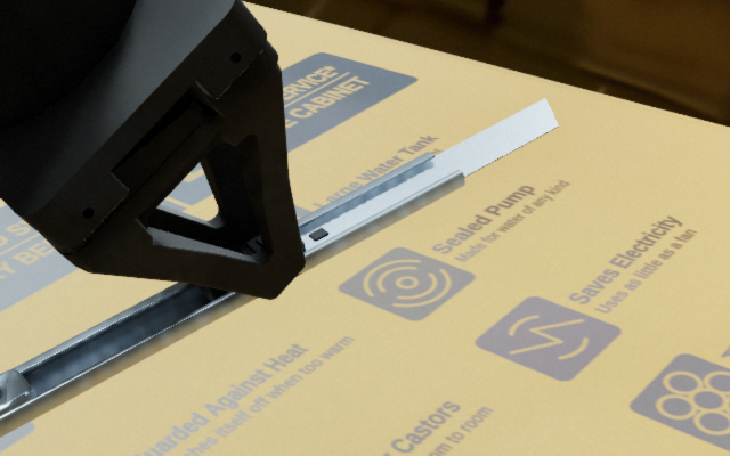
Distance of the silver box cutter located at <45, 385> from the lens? 34.7 cm
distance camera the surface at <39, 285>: 57.6 cm
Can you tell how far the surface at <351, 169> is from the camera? 66.0 cm
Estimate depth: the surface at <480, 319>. 53.9 cm
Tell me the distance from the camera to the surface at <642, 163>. 65.2 cm
